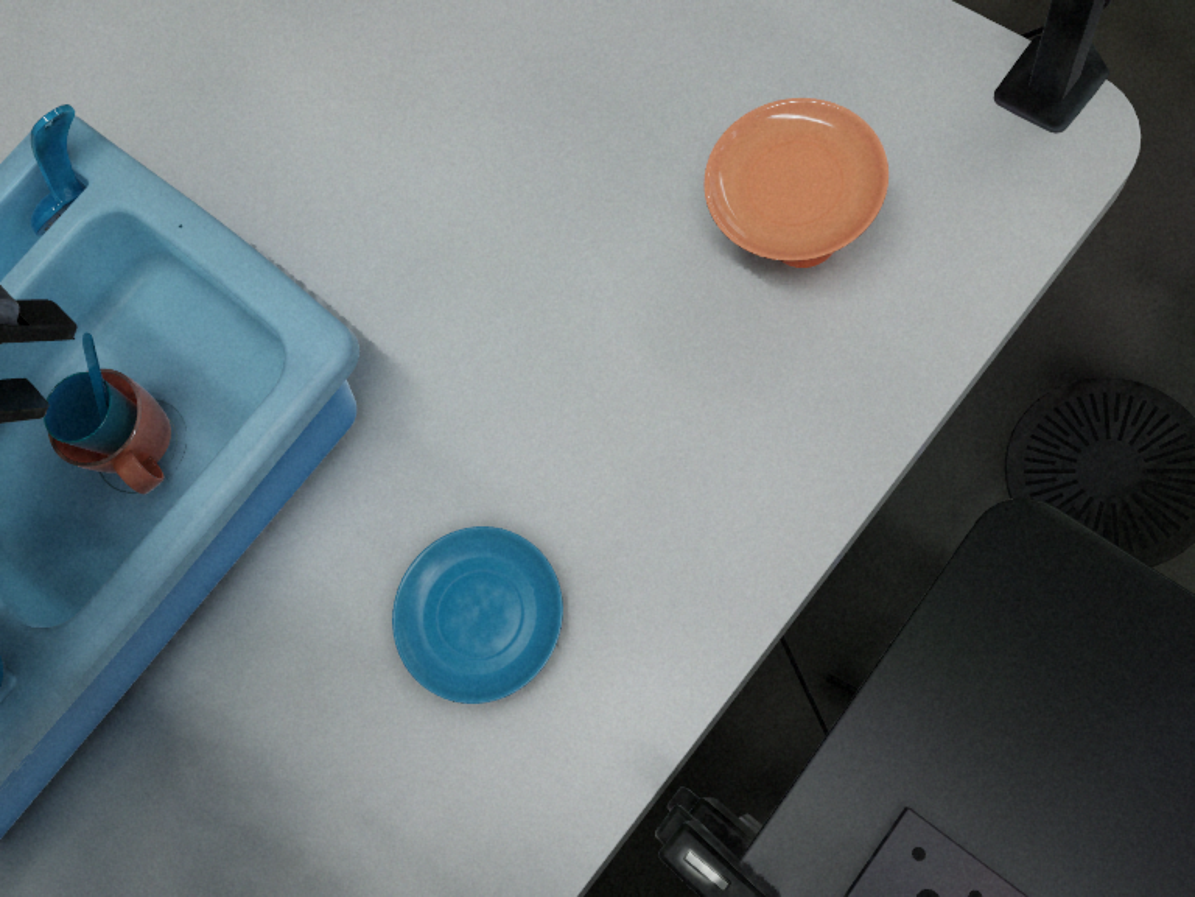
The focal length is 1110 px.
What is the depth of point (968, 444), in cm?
125.9
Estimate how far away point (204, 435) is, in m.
0.652
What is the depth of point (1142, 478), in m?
1.211
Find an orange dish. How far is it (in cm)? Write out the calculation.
Location: (784, 153)
Opposite edges: (705, 179), (888, 179)
Size in the image = 888 - 705 = 183 px
Real size ≈ 9.8 cm
Distance = focal length * real size / size in the image = 1110 * 9.8 / 183 = 59.4 cm
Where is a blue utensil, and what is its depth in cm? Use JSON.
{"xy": [64, 178], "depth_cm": 64.9}
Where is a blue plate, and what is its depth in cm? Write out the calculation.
Location: (450, 620)
Opposite edges: (414, 678), (541, 551)
Size in the image = sqrt((541 - 414)^2 + (678 - 551)^2) = 180 px
Real size ≈ 9.9 cm
Distance = focal length * real size / size in the image = 1110 * 9.9 / 180 = 61.0 cm
